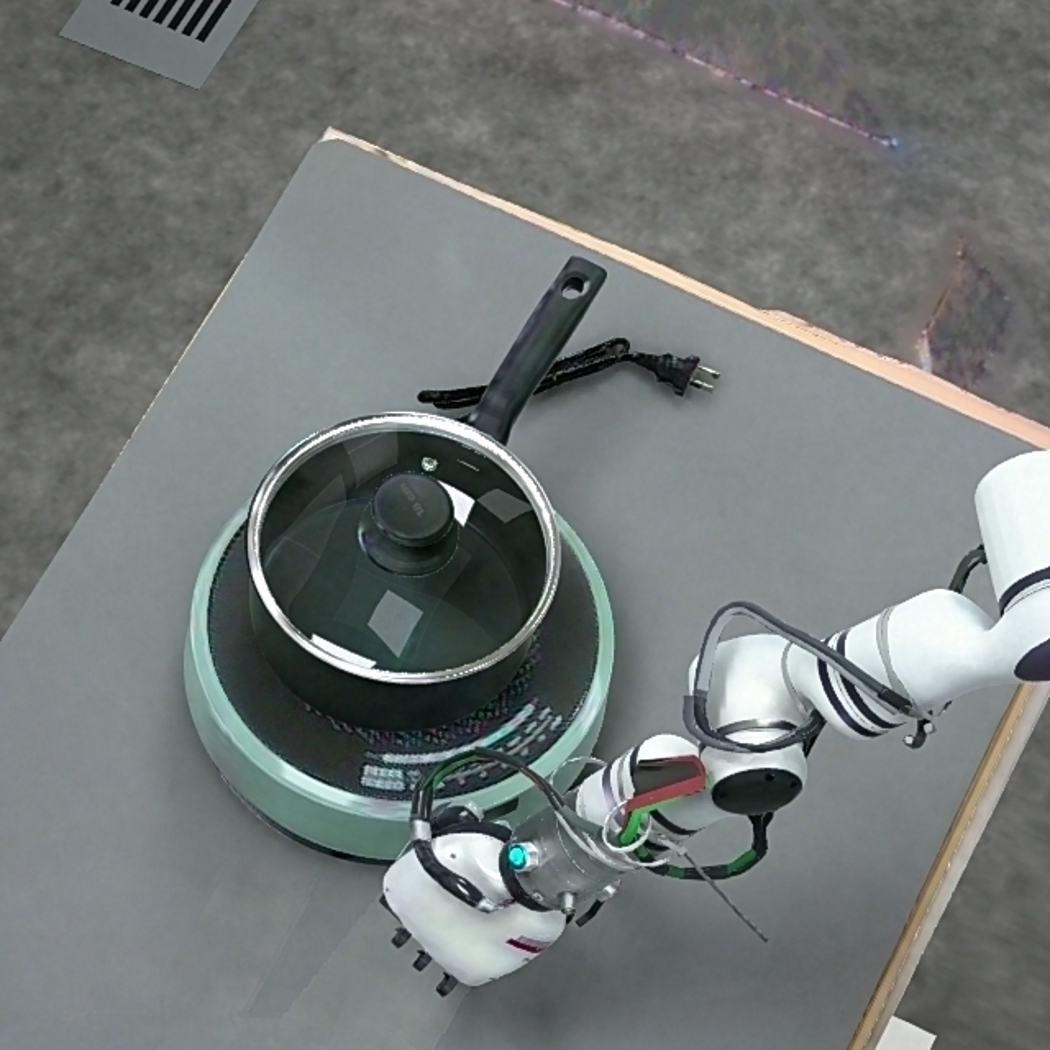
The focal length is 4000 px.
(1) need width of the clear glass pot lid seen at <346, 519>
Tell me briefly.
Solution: Around 0.6 feet across.
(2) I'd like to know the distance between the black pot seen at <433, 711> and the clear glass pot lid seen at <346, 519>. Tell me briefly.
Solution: Just about 0.4 feet.
